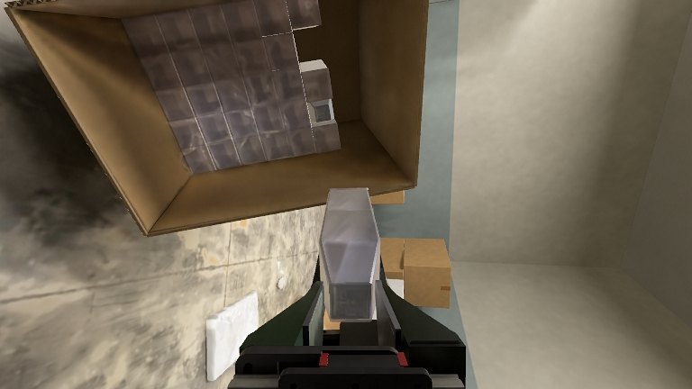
Give me the range from the camera to point (332, 154). Use centimeters.
Answer: 53.9
depth from camera for point (150, 310)
Use centimeters.
Answer: 53.2
Order point (356, 62) and point (265, 99) by distance to the camera: which is closest?
Answer: point (265, 99)
Which sits in front relative to the camera, point (31, 328) or point (126, 313)?
Answer: point (31, 328)
depth from camera for point (247, 181)
Use centimeters.
Answer: 48.4
distance point (150, 310) and point (31, 328)
Use centimeters.
Answer: 17.6
Distance of point (126, 313) relative to point (332, 154)? Use centimeters.
Answer: 45.5
